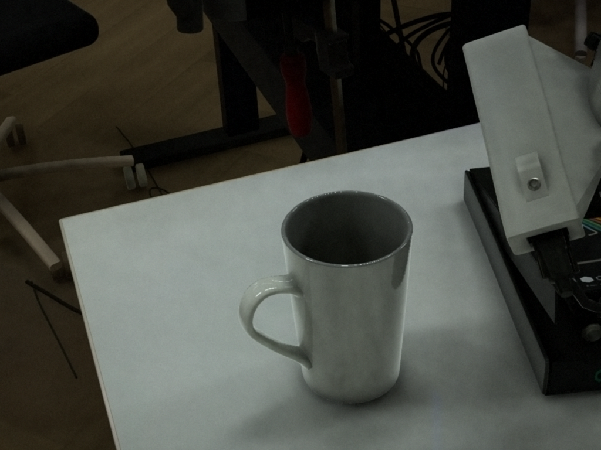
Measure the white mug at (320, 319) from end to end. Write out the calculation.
Real size ≈ 14.0 cm
Opposite edges: (313, 391), (333, 191)
Apparent size = √((333 − 313)² + (391 − 191)²) = 201 px
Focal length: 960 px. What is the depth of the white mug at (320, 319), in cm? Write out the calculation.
Depth = focal length × real size / apparent size = 960 × 14.0 / 201 = 66.9 cm
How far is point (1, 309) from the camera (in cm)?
188.9
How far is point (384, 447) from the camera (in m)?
0.63
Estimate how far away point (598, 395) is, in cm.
65.9
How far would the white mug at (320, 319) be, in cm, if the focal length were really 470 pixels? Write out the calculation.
Depth = focal length × real size / apparent size = 470 × 14.0 / 201 = 32.7 cm
